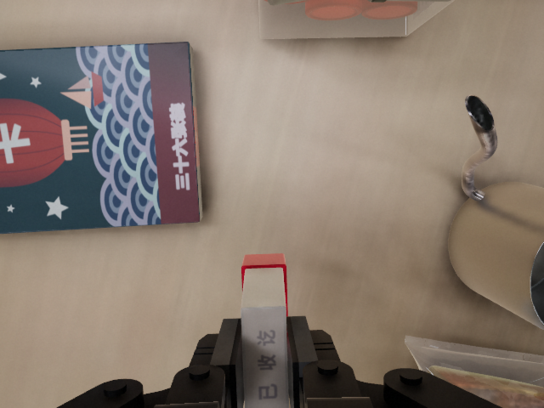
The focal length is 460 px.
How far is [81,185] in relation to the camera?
0.820 feet

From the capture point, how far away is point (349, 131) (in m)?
0.267

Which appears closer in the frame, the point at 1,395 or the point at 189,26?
the point at 189,26

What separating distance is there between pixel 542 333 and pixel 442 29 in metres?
0.194

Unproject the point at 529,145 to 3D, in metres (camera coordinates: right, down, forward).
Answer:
(0.151, -0.034, 0.270)

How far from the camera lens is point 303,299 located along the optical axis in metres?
0.280

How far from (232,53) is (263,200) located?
85 millimetres

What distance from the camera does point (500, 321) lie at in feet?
0.931

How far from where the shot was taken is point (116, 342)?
281mm

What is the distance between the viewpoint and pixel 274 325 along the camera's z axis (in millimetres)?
136

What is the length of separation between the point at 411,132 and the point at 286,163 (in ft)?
0.247

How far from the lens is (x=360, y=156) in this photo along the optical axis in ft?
0.883

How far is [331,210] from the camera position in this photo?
0.273m

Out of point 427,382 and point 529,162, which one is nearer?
point 427,382

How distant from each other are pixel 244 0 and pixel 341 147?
0.098 m

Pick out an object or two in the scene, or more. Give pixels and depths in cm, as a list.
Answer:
- silver metal container [503,218]: 22.9 cm

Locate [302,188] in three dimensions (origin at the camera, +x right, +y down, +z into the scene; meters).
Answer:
(0.018, -0.009, 0.271)

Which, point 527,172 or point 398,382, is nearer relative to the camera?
point 398,382
